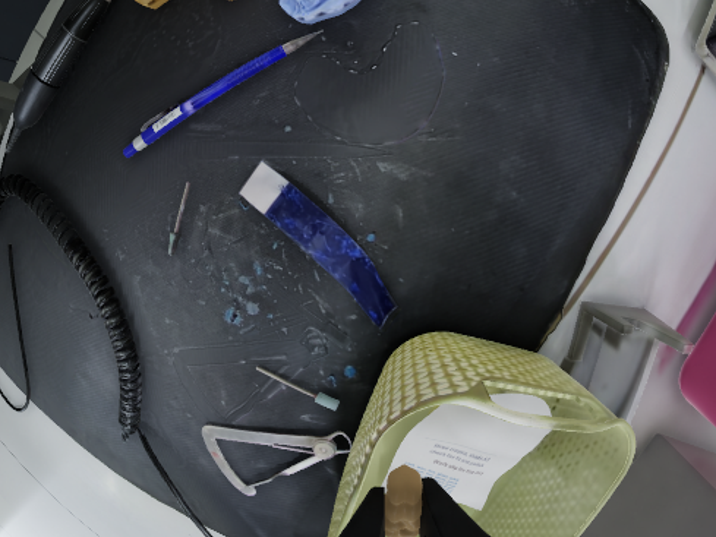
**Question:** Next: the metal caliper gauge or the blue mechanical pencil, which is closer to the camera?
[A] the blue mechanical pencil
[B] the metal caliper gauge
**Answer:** [A]

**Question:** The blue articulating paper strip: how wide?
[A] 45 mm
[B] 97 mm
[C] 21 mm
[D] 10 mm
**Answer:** [C]

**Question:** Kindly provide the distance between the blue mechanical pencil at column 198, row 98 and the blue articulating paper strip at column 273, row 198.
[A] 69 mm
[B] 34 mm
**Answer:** [A]

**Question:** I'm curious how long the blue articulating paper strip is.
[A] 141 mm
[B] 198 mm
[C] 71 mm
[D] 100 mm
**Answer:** [D]

